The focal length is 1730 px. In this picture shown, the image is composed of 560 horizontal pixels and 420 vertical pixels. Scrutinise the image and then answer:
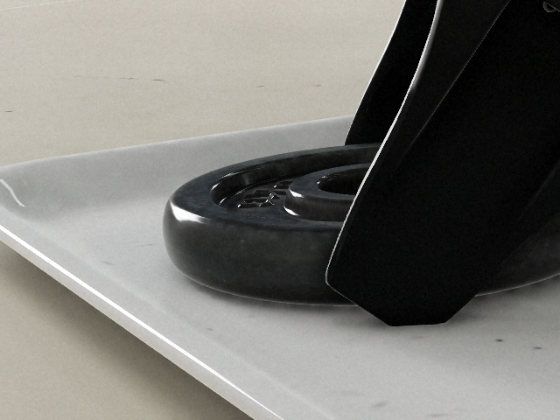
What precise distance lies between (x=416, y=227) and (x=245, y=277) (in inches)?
1.59

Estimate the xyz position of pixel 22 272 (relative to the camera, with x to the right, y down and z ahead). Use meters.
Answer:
(-0.058, 0.014, 0.387)

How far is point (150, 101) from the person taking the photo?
61.8 cm

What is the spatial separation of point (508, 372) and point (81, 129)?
1.014 ft

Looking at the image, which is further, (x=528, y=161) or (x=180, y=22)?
(x=180, y=22)

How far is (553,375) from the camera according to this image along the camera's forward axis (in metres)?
0.281

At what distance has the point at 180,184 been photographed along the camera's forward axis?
445 mm

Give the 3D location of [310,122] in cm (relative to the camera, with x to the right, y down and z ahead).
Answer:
(0.8, -2.4, 47.1)

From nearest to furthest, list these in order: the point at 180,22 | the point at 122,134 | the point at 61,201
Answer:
the point at 61,201
the point at 122,134
the point at 180,22

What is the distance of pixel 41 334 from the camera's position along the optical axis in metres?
0.338

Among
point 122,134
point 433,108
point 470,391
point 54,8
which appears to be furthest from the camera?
point 54,8

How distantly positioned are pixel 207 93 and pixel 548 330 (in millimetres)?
339

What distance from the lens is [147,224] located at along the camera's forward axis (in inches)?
16.06

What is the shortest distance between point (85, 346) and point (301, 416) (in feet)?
0.320

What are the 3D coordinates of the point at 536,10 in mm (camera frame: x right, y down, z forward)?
(44, -34, 299)

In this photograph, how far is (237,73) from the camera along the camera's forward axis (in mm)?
676

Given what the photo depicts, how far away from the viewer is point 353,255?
312 mm

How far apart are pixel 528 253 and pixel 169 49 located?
45.1 centimetres

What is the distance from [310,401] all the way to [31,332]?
8.7 centimetres

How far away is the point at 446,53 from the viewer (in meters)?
0.292

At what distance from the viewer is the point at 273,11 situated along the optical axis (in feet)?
2.905

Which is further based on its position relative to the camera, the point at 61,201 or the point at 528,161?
the point at 61,201

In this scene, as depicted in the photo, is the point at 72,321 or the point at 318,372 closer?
the point at 318,372
